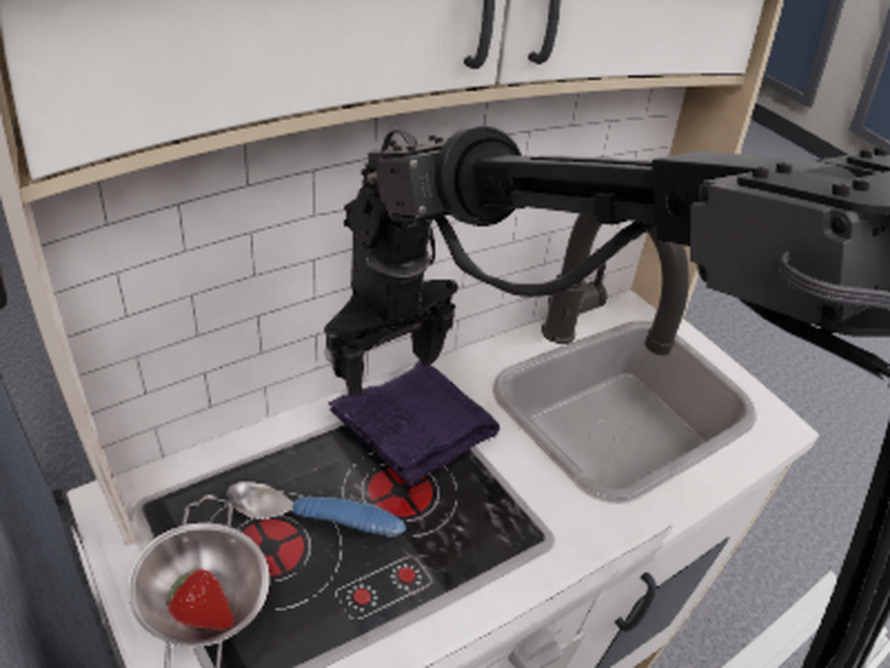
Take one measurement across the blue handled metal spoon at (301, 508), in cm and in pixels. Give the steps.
Actual span ≈ 14.0 cm
Endpoints: (226, 495), (405, 528)
Apparent span = √((405 − 226)² + (528 − 495)²) = 182 px
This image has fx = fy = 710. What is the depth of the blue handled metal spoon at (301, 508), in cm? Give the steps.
Depth = focal length × actual span / apparent span = 710 × 14.0 / 182 = 54.6 cm
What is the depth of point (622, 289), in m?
0.79
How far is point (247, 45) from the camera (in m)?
0.33
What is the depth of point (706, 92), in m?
0.59
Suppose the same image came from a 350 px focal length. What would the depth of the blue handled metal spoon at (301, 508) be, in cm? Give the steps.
Depth = focal length × actual span / apparent span = 350 × 14.0 / 182 = 26.9 cm
